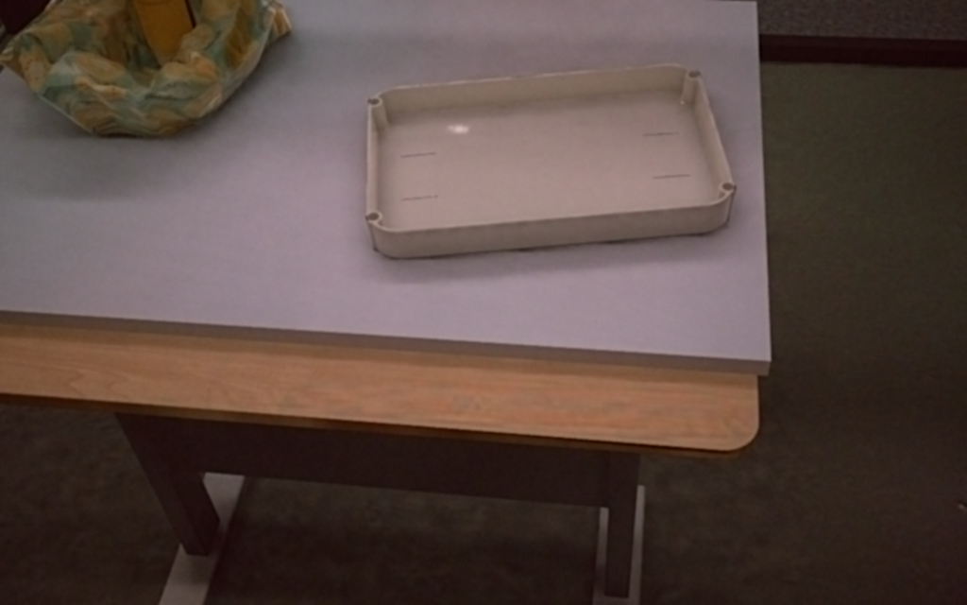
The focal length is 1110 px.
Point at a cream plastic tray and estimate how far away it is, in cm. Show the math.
Position in the image: (569, 160)
Endpoints: (367, 175), (722, 145)
Apparent span = sqrt((722 - 367)^2 + (175 - 145)^2) = 356 px
Physical span: about 32.8 cm
Distance = focal length * physical span / apparent span = 1110 * 32.8 / 356 = 102.3 cm
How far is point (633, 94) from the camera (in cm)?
109.6
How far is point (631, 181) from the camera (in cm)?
101.0
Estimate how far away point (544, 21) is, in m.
1.202
